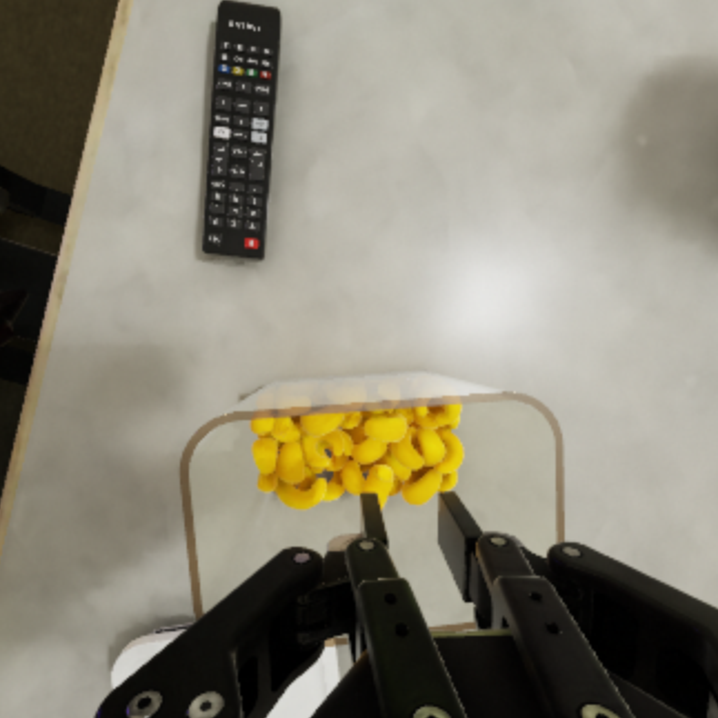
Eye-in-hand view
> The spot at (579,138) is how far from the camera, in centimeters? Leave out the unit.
31.4
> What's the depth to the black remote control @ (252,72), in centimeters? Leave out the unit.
26.8
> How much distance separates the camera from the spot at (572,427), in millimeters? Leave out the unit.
331
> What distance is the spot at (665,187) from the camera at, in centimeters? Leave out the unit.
32.3
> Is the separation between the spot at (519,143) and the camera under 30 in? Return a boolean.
true
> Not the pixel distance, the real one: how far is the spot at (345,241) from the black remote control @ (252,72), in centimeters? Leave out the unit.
12.3
